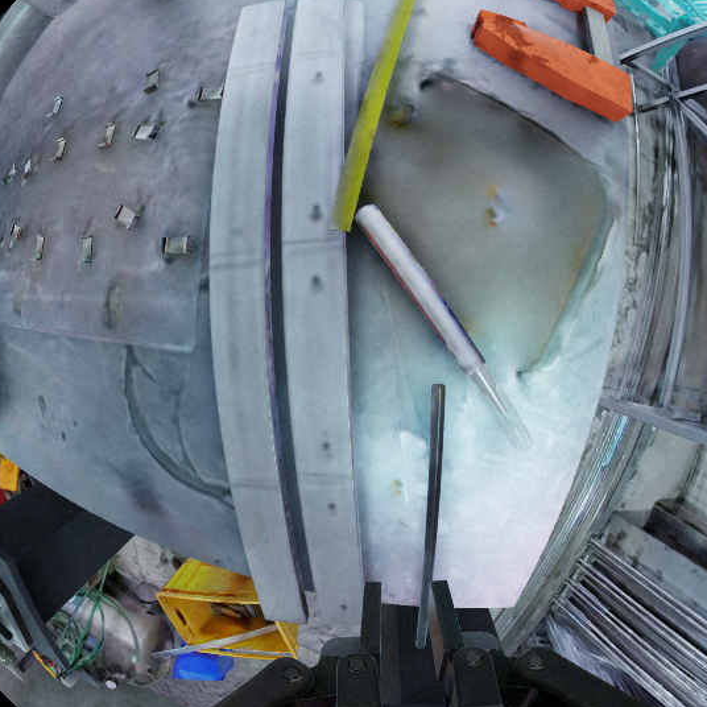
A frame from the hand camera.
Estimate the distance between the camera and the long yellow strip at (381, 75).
Estimated at 12 cm.
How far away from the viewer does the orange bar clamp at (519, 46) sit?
Estimated at 11 cm.
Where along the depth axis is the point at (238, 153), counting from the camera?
Its depth is about 13 cm.
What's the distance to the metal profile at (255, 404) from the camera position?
Roughly 14 cm from the viewpoint.
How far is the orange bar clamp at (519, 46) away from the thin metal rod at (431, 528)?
That's roughly 24 cm.
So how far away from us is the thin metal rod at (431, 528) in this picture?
15 cm.
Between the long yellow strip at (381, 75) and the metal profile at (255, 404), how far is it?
About 16 cm, straight-line.
